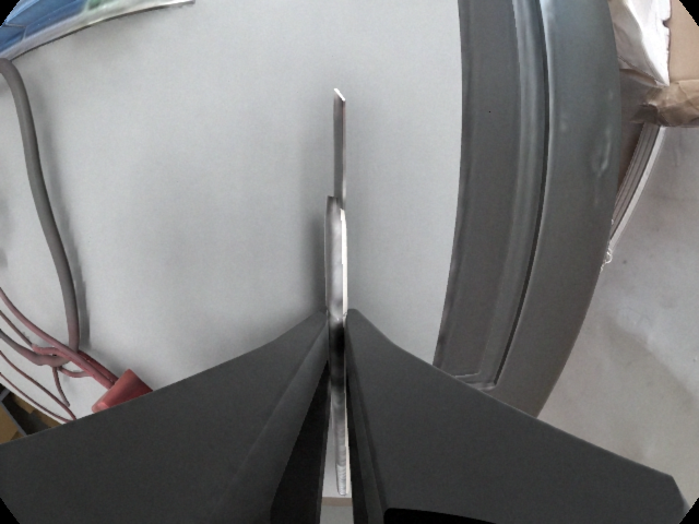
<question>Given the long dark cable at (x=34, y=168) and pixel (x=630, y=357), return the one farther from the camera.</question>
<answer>That would be pixel (x=630, y=357).</answer>
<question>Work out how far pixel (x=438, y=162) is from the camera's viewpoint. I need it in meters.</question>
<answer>I'd estimate 0.069 meters.</answer>
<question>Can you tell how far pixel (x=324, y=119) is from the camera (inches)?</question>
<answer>It's roughly 2.5 inches from the lens.</answer>
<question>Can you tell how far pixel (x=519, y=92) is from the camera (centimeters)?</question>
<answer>Approximately 7.4 centimeters.</answer>
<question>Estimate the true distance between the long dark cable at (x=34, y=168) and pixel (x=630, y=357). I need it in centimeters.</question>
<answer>Roughly 83.4 centimeters.</answer>
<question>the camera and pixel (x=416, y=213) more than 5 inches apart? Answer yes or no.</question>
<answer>No.</answer>
